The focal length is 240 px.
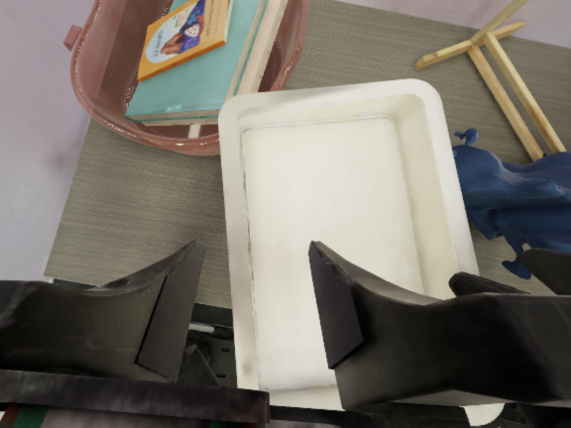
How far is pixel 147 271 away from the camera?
83mm

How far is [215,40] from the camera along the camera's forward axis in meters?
0.358

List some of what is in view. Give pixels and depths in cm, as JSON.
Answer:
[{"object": "folder", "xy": [253, 77], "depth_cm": 34.4}, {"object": "wooden clothes rack", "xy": [548, 136], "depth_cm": 56.1}, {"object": "orange book", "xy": [198, 23], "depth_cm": 38.2}, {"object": "white box", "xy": [426, 157], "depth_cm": 22.6}, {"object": "teal board", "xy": [204, 77], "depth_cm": 35.3}]

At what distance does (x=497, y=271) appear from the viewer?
0.549 meters

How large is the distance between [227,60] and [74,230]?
0.401 metres

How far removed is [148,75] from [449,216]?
504 millimetres

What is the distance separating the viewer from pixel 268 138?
235 millimetres

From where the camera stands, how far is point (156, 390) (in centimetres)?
2.5

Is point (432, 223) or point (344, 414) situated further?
point (432, 223)

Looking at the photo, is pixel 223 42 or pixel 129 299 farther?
pixel 223 42

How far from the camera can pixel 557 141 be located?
55.9 centimetres

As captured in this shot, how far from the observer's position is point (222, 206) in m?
0.448

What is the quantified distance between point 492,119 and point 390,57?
10.23 inches

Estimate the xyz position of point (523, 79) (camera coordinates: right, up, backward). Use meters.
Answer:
(0.525, 0.306, -0.641)

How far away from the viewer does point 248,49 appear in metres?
0.360

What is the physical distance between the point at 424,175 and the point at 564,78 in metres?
0.724

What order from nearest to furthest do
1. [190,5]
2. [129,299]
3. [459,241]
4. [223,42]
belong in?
[129,299] → [459,241] → [223,42] → [190,5]

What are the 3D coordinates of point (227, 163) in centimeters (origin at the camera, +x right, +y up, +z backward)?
(-5.1, 4.1, -19.0)
